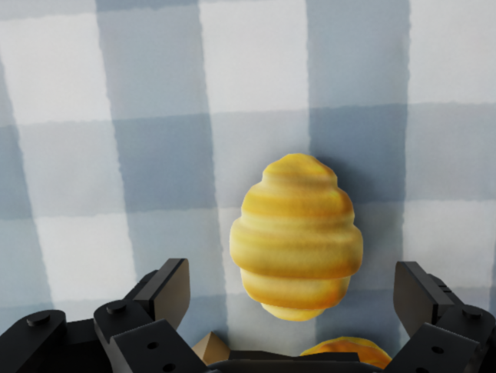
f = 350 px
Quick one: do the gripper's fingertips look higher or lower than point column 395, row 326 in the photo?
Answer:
higher
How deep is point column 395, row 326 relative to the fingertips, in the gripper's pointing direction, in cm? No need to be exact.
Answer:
5 centimeters
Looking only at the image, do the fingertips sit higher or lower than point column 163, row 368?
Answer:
higher
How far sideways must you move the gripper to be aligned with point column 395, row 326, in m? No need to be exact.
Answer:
right 0.06 meters
